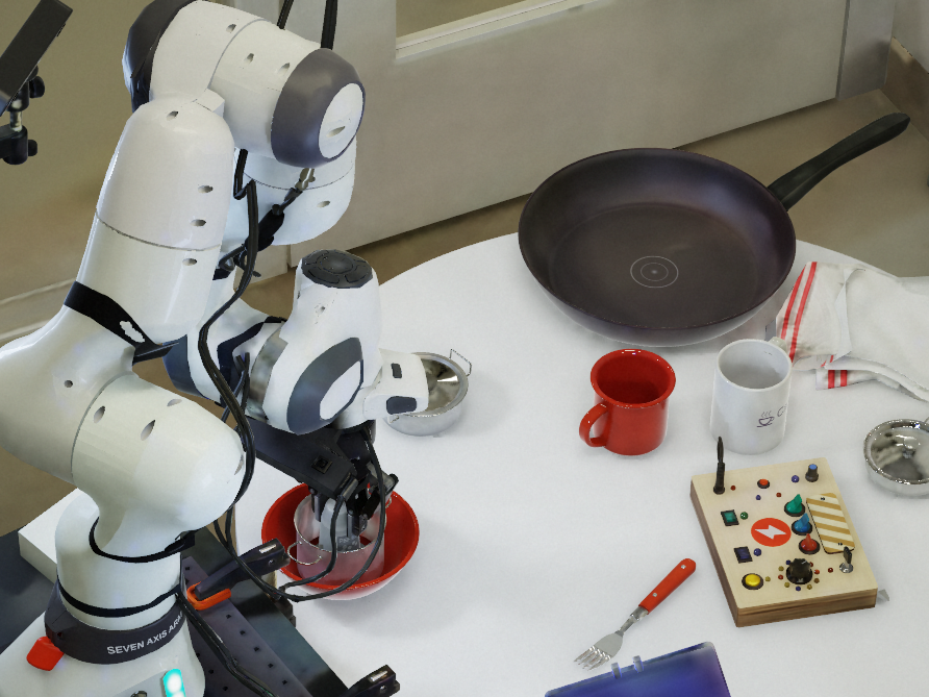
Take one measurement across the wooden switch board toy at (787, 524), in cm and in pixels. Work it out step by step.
Physical span ≈ 15.7 cm
Edge pixels: (709, 553), (845, 504)
Apparent span = √((845 - 709)² + (553 - 504)²) = 145 px
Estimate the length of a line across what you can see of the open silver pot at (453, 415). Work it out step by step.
Physical span ≈ 7.3 cm
Edge pixels: (392, 429), (459, 415)
Apparent span = √((459 - 392)² + (429 - 415)²) = 68 px
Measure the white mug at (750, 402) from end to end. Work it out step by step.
Physical span ≈ 12.4 cm
Edge pixels: (745, 455), (756, 339)
Apparent span = √((756 - 745)² + (455 - 339)²) = 117 px
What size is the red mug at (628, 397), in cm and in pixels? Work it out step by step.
Physical span ≈ 11.5 cm
Edge pixels: (617, 454), (639, 349)
Apparent span = √((639 - 617)² + (454 - 349)²) = 107 px
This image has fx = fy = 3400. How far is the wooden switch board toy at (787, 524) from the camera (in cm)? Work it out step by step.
Distance = focal length · physical span / apparent span = 3400 · 15.7 / 145 = 368.1 cm
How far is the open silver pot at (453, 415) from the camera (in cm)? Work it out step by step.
Distance = focal length · physical span / apparent span = 3400 · 7.3 / 68 = 365.0 cm
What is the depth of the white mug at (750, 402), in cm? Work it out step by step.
Distance = focal length · physical span / apparent span = 3400 · 12.4 / 117 = 360.3 cm
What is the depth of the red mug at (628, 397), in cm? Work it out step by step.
Distance = focal length · physical span / apparent span = 3400 · 11.5 / 107 = 365.4 cm
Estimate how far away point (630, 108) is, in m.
5.08
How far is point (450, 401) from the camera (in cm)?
365.1
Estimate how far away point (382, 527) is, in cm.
332.2
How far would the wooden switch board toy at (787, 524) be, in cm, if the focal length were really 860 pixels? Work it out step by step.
Distance = focal length · physical span / apparent span = 860 · 15.7 / 145 = 93.1 cm
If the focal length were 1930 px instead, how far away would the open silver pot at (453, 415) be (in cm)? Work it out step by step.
Distance = focal length · physical span / apparent span = 1930 · 7.3 / 68 = 207.2 cm
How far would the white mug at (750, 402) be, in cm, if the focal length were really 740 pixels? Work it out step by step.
Distance = focal length · physical span / apparent span = 740 · 12.4 / 117 = 78.4 cm
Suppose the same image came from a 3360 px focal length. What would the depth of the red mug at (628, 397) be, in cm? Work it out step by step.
Distance = focal length · physical span / apparent span = 3360 · 11.5 / 107 = 361.1 cm
